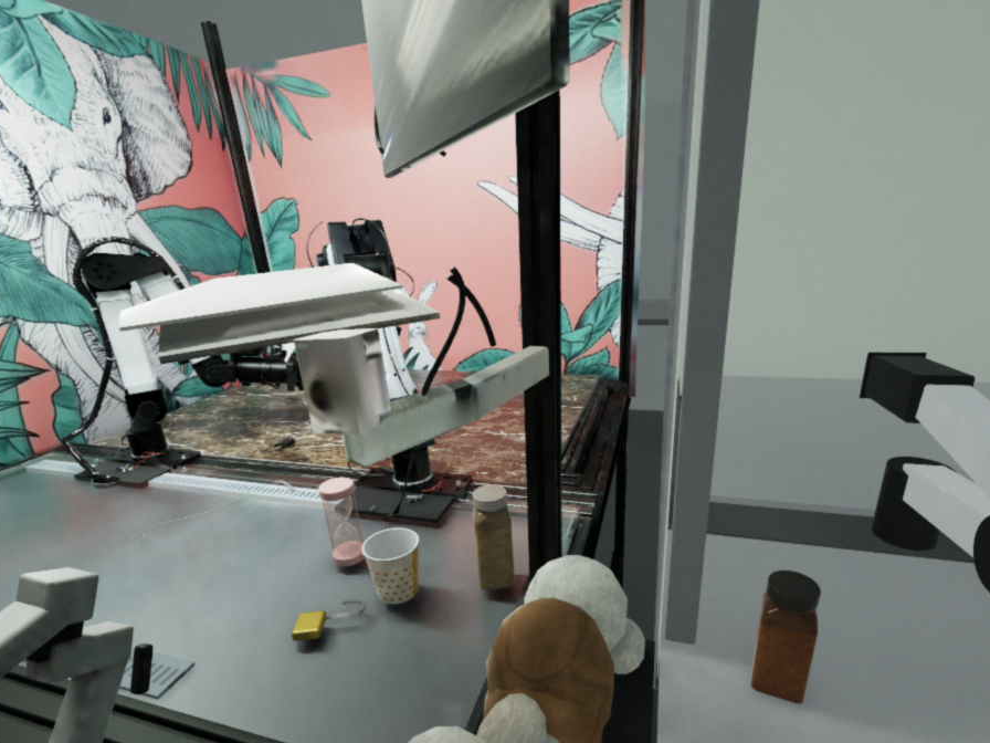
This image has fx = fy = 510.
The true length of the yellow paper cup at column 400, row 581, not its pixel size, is 8.8 centimeters.
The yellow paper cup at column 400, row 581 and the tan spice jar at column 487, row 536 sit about 11.3 centimeters from each other.
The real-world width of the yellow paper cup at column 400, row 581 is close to 5.7 centimeters.
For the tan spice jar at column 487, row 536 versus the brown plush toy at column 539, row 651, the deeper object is the tan spice jar.
